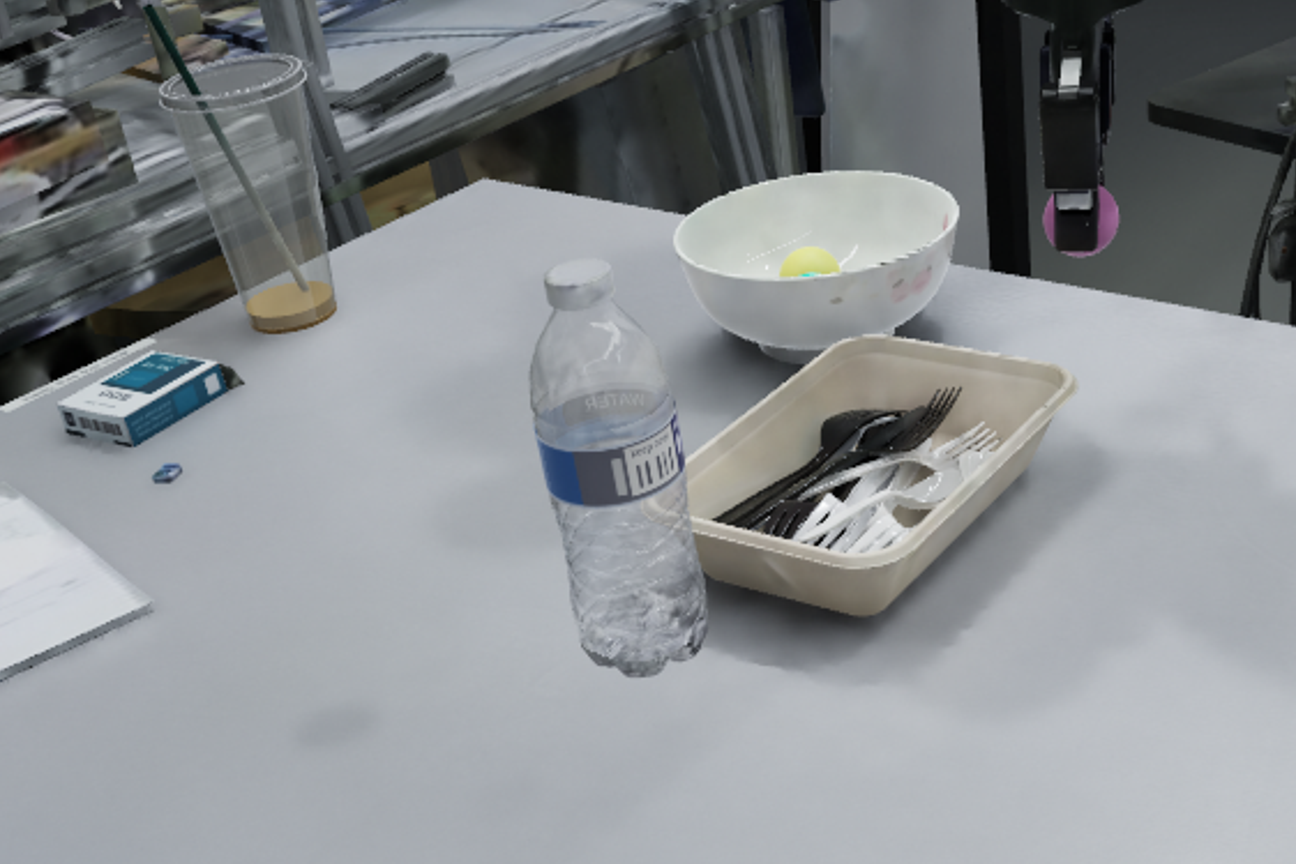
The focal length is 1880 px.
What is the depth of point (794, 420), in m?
1.023
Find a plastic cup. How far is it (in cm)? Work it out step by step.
Position in the image: (240, 155)
Opposite edges: (238, 108), (286, 333)
Span in pixels = √((286 - 238)² + (333 - 108)²) = 230 px
Real span ≈ 16.3 cm
Distance = focal length × real span / span in pixels = 1880 × 16.3 / 230 = 133.2 cm
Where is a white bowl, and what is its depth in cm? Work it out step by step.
Position in the image: (879, 289)
Opposite edges: (699, 301), (958, 214)
Span in pixels = √((958 - 699)² + (301 - 214)²) = 273 px
Real span ≈ 17.0 cm
Distance = focal length × real span / span in pixels = 1880 × 17.0 / 273 = 117.1 cm
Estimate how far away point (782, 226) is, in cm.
123.7
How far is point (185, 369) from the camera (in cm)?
122.3
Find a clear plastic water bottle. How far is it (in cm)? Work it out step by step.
Position in the image: (605, 376)
Opposite edges: (551, 503), (687, 476)
Span in pixels = √((687 - 551)² + (503 - 476)²) = 139 px
Real span ≈ 6.2 cm
Distance = focal length × real span / span in pixels = 1880 × 6.2 / 139 = 83.9 cm
